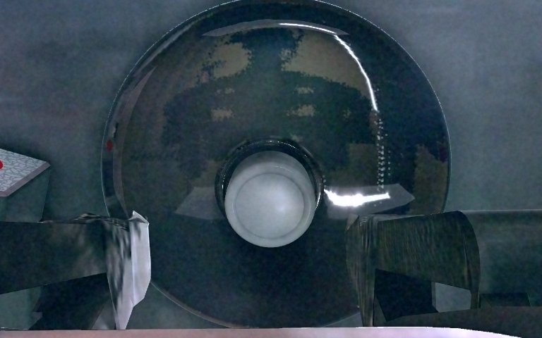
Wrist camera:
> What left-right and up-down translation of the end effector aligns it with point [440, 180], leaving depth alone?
Right: 60 mm, up: 2 mm
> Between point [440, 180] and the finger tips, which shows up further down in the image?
The finger tips
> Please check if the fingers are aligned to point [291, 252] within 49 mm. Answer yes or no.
Yes
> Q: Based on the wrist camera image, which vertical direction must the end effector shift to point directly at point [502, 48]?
Up
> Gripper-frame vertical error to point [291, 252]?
Down: 21 mm
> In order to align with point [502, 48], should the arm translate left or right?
Right
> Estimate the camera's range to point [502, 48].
195 mm
